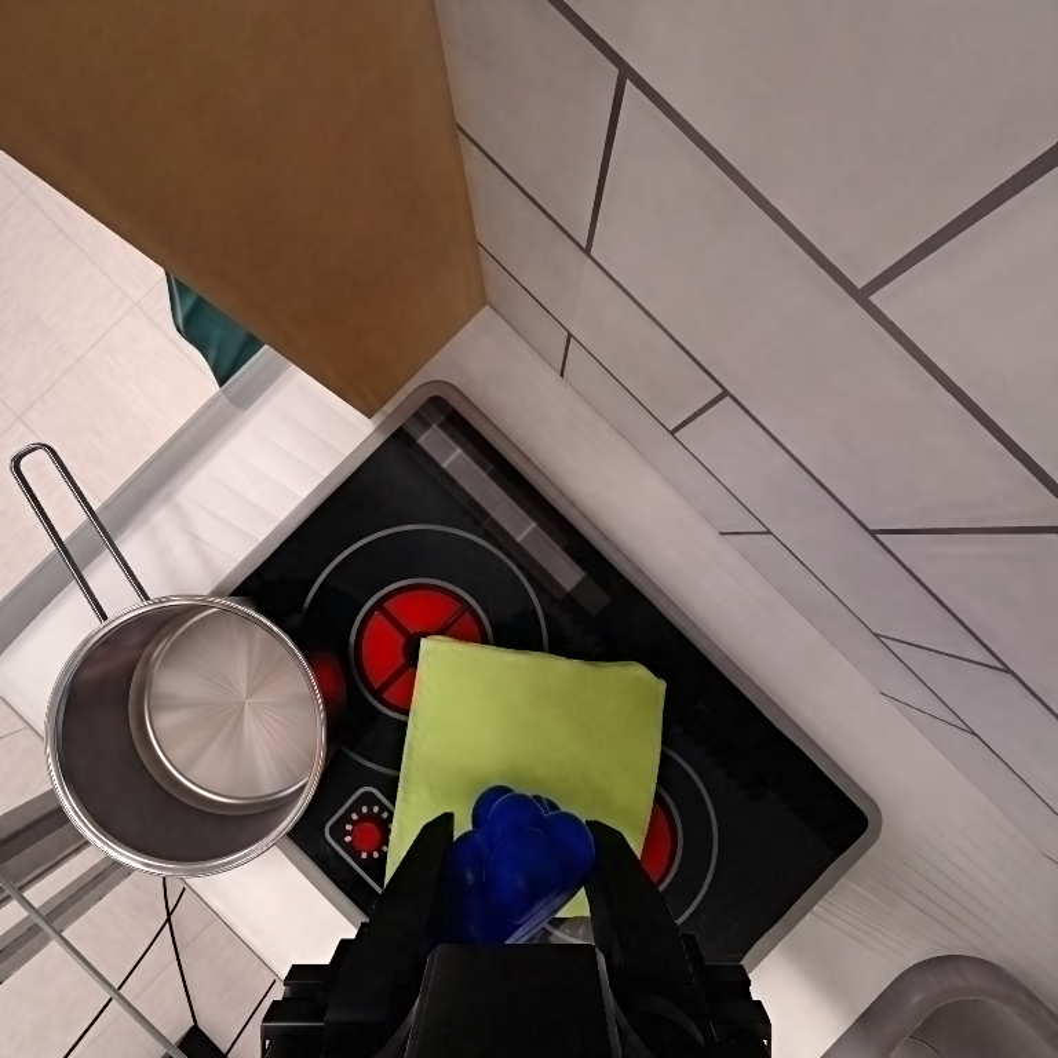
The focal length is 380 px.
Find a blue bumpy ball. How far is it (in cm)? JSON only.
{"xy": [513, 887], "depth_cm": 9.1}
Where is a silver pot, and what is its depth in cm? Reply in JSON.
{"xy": [179, 765], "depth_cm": 15.8}
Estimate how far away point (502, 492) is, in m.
0.162
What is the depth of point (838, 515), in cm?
9.7
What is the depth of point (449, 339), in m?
0.166
